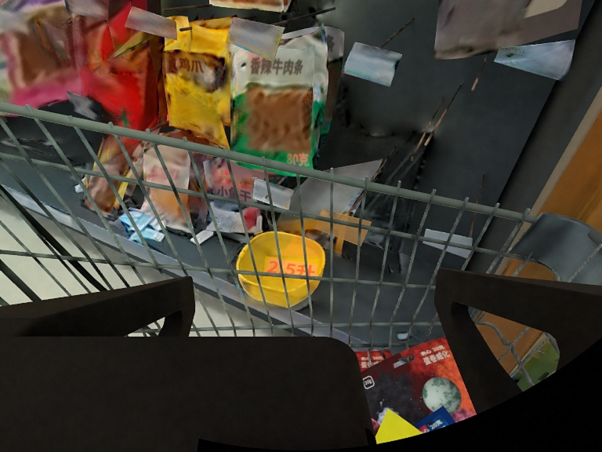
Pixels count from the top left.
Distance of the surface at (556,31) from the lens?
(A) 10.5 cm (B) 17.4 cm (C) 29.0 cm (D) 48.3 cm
(D)
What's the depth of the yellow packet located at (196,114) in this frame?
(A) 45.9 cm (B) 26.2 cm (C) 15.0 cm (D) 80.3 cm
(D)
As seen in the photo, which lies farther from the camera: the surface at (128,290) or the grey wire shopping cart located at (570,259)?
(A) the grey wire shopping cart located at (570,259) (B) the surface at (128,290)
(A)
